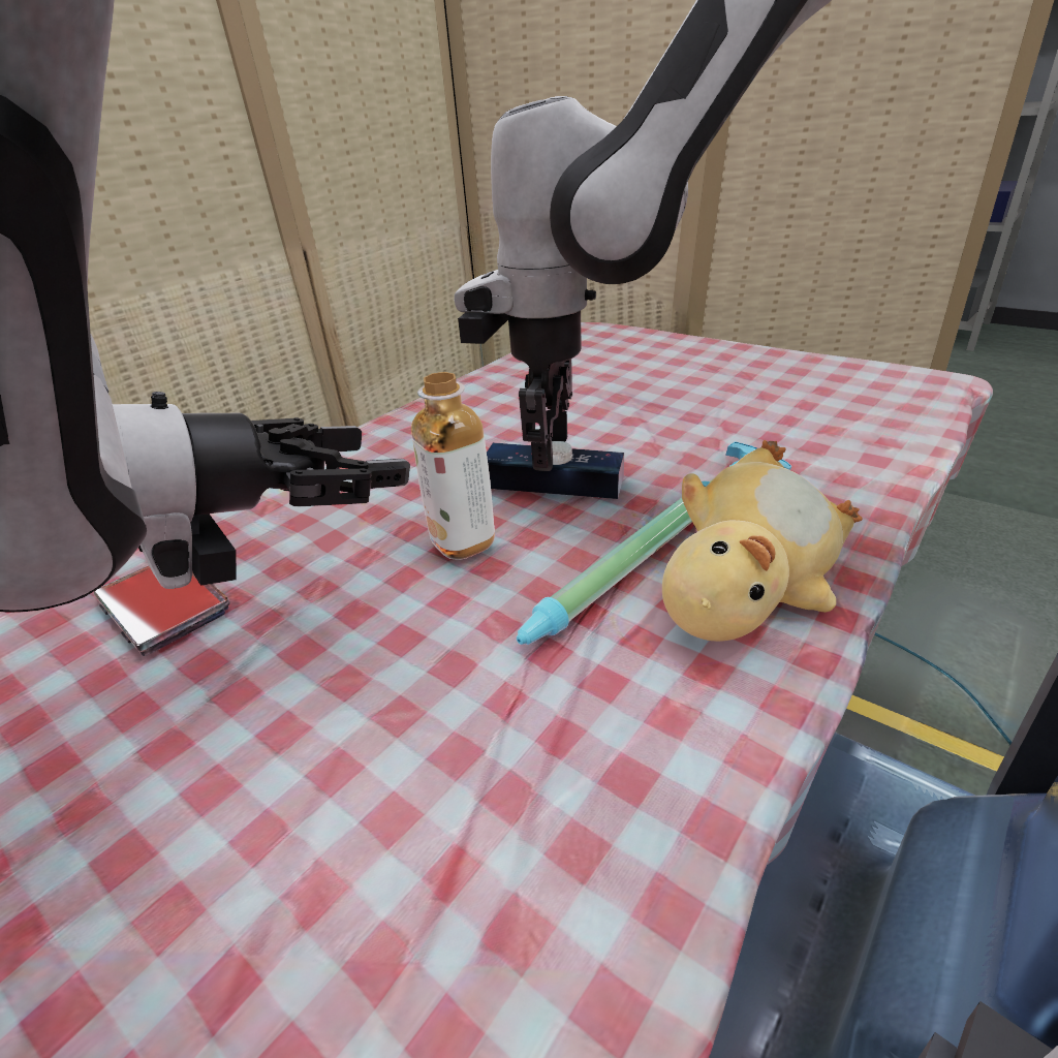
the orange juice drink bottle @ column 440, row 433 width estimate - 3 in
the green water gun depth (from camera) - 25 in
the orange juice drink bottle @ column 440, row 433 end-to-end length - 7 in
